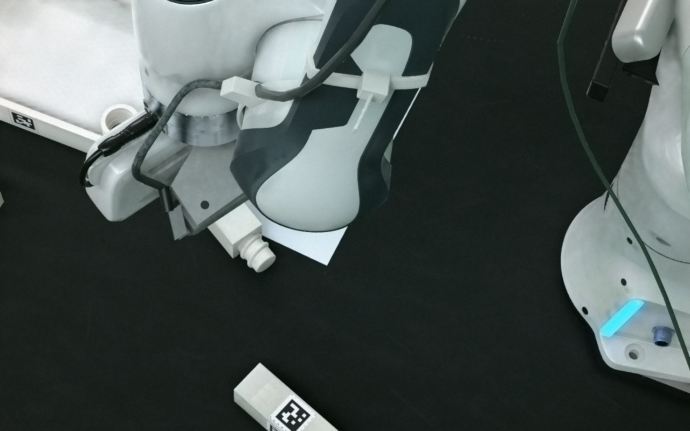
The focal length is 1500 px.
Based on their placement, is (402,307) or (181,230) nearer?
(181,230)

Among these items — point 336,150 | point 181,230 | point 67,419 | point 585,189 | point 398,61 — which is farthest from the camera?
point 585,189

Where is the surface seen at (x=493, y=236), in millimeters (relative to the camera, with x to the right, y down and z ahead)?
(125, 18, 1267)

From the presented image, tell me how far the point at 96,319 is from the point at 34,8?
29.6cm

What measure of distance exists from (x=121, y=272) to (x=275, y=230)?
0.433 feet

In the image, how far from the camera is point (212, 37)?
36.48 inches

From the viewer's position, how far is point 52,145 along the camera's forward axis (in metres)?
1.278

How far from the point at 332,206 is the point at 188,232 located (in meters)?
0.185

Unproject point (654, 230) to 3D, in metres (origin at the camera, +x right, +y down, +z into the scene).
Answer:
(0.220, 0.011, 1.069)

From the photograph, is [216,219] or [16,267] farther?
[16,267]

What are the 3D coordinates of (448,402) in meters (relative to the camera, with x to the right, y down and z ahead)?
(0.083, 0.150, 1.206)

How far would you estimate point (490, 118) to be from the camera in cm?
131.3

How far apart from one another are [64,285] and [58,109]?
0.523ft

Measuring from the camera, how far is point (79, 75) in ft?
4.262

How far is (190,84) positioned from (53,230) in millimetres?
332

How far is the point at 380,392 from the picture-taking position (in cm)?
120.6

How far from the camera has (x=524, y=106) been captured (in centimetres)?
132.0

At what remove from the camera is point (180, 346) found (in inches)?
47.70

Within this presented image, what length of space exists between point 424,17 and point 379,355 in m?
0.489

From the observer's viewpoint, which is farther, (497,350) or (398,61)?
(497,350)

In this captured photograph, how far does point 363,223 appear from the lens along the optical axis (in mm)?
1265

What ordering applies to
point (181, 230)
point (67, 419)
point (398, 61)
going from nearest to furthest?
point (398, 61), point (181, 230), point (67, 419)

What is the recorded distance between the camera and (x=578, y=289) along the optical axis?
1.210 meters
